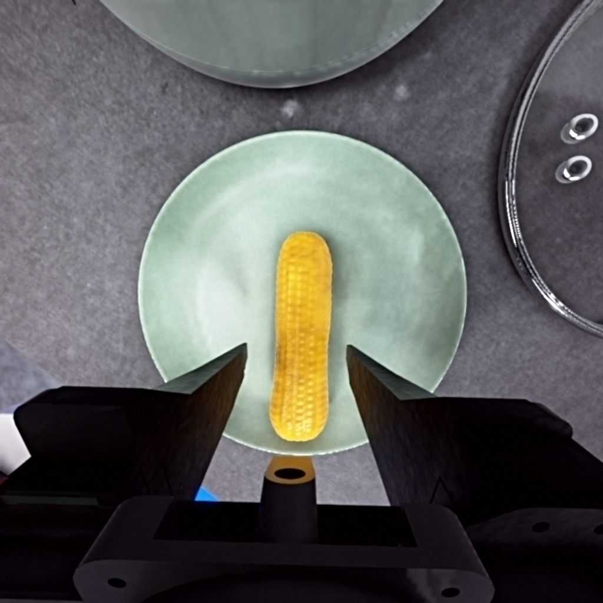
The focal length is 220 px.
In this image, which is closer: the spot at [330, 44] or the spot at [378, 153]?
the spot at [330, 44]
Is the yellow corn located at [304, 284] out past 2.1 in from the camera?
yes
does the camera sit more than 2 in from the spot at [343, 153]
yes
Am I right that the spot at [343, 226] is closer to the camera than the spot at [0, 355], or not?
yes
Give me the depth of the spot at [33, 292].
about 6.5 in
